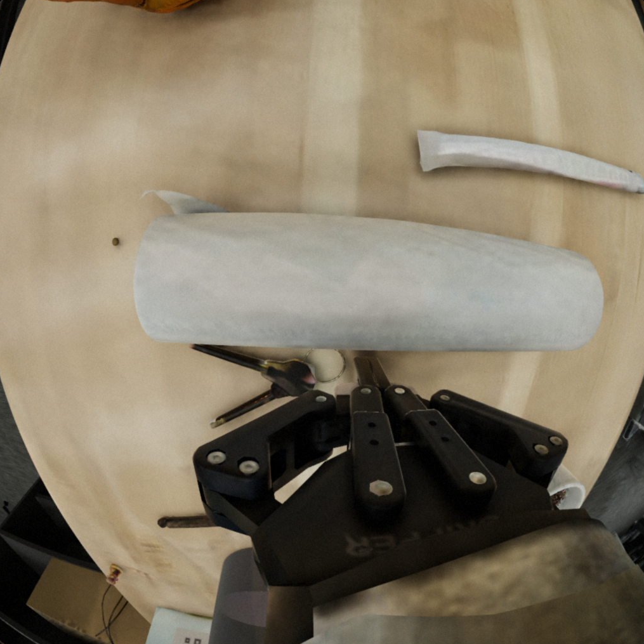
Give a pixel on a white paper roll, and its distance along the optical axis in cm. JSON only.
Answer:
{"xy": [426, 268], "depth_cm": 10.2}

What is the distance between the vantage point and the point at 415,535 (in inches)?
2.24

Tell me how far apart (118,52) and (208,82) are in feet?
0.24

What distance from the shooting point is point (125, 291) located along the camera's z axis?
0.15 meters

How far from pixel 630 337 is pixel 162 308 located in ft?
1.07

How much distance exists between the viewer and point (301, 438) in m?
0.12

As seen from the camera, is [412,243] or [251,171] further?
[251,171]

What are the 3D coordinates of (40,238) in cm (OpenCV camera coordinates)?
(-17.8, -5.3, 13.7)

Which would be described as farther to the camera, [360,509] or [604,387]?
[604,387]

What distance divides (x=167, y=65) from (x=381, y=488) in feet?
0.69

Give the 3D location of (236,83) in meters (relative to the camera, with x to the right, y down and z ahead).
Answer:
(-0.043, -0.121, 0.122)

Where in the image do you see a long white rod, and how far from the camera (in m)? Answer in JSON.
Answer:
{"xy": [504, 152], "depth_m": 0.125}

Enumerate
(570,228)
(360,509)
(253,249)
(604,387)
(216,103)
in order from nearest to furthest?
1. (360,509)
2. (253,249)
3. (216,103)
4. (570,228)
5. (604,387)

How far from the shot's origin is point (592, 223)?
0.483 feet

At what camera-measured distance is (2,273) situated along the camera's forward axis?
0.458 ft

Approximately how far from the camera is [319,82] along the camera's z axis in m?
0.12

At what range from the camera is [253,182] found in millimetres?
138

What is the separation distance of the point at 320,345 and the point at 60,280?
6.58 inches

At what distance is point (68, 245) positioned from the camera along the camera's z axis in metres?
0.14
